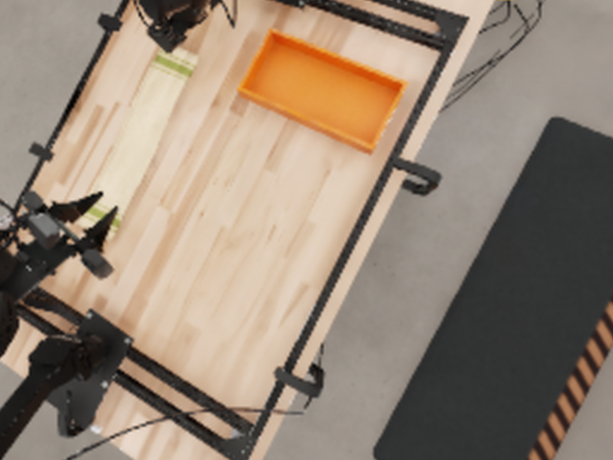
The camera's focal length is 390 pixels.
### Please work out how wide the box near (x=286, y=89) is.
About 164 mm

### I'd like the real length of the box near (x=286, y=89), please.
About 314 mm

